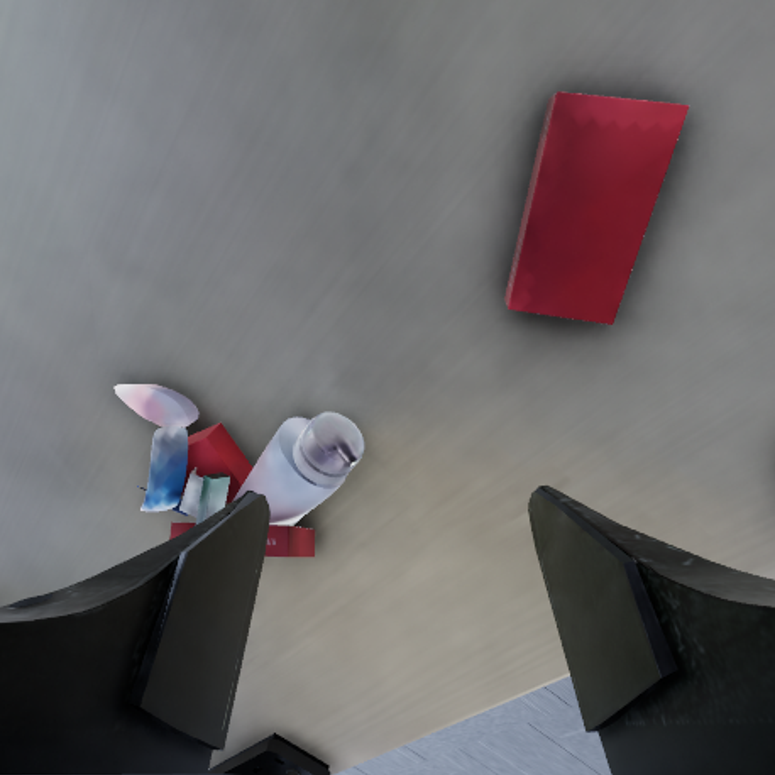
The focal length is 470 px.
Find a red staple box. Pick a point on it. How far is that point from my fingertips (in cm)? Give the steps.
Where the fingertips would meet: at (394, 488), depth ≈ 14.5 cm
Red staple box: at (606, 186), depth ≈ 15.7 cm
Ahead = object depth − fingertip depth = 15.7 − 14.5 = 1.2 cm
Right of the fingertips ≈ 7.1 cm
Down from the fingertips ≈ -9.8 cm
Straight-line distance = √(ahead² + right² + down²) = √(1.2² + 7.1² + (-9.8)²) = 12.2 cm
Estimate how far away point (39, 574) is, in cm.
36.4
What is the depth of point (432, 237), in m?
0.19
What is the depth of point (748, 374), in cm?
19.6
